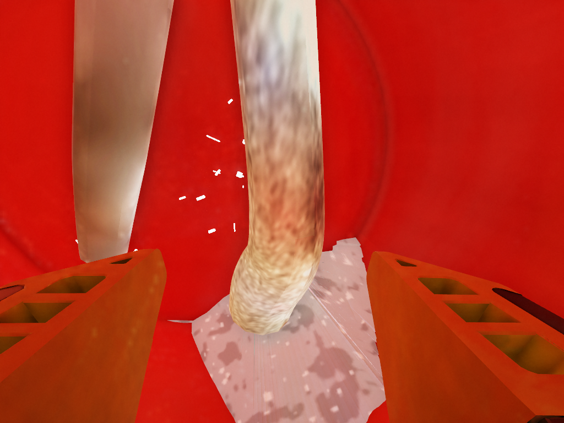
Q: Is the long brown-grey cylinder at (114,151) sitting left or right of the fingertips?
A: left
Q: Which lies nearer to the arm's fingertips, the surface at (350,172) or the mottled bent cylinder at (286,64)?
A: the mottled bent cylinder at (286,64)
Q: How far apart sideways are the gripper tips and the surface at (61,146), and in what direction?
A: left by 0.100 meters
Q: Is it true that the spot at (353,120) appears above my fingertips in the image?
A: yes
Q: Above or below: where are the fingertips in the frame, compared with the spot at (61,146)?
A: below
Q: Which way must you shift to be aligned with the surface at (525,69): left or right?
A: right
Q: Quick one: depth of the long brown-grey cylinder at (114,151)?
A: 0.109 meters
